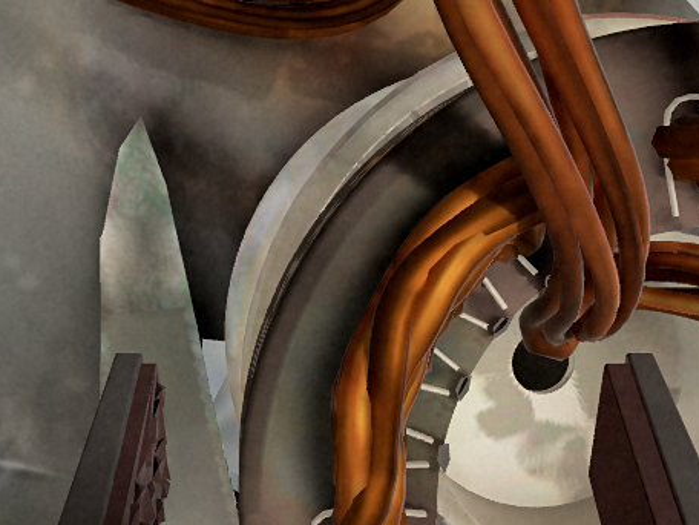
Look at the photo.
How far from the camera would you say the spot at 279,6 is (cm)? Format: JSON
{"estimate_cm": 29.1}
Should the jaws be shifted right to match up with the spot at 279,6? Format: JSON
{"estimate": false}
